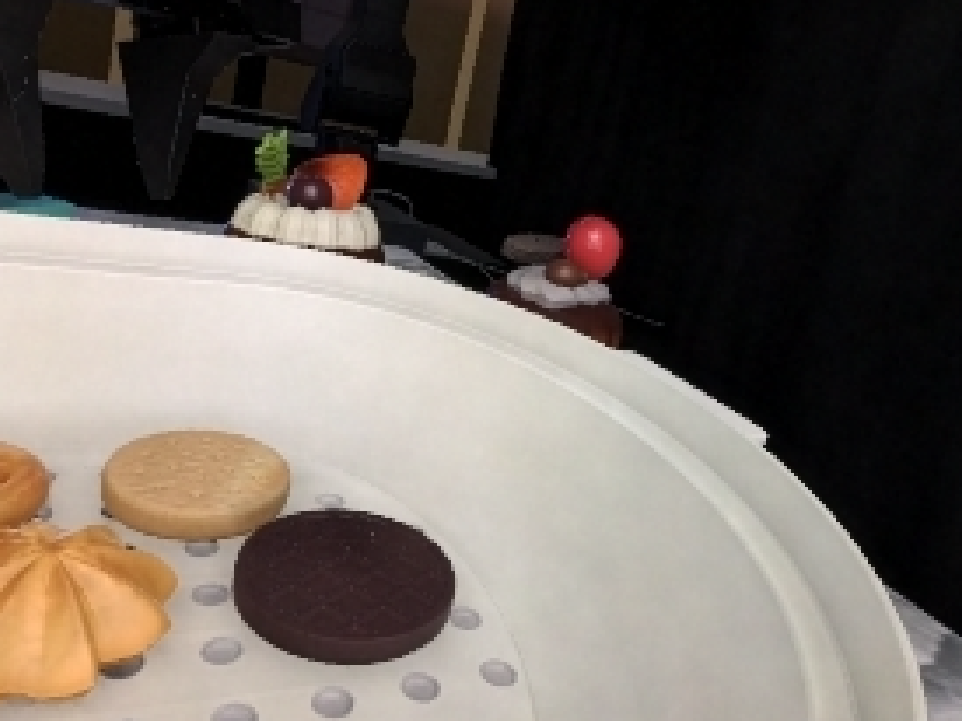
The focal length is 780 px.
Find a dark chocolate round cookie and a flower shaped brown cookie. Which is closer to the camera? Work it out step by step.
Dark chocolate round cookie: at (295, 579), depth ≈ 15.2 cm
Flower shaped brown cookie: at (54, 628), depth ≈ 12.3 cm
Comparison: 12.3 < 15.2
Answer: flower shaped brown cookie
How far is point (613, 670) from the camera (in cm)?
15.1
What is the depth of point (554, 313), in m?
0.278
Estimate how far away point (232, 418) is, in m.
0.224
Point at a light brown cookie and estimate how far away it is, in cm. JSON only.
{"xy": [243, 491], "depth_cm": 17.5}
